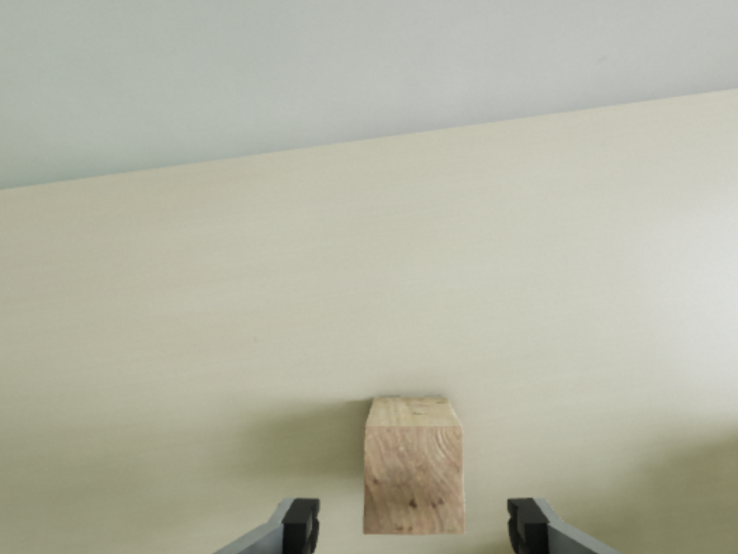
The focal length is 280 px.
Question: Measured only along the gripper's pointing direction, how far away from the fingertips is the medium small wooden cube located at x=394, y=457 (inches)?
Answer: ~0.8 inches

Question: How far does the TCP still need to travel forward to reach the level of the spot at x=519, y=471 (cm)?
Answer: ~7.1 centimeters

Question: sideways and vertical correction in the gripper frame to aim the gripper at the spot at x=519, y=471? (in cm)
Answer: right by 7.2 centimeters, down by 2.0 centimeters

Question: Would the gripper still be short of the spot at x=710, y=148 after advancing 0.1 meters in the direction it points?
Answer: nope

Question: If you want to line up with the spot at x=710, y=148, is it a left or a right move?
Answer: right

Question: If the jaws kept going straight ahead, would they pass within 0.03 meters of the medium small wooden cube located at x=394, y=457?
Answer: yep

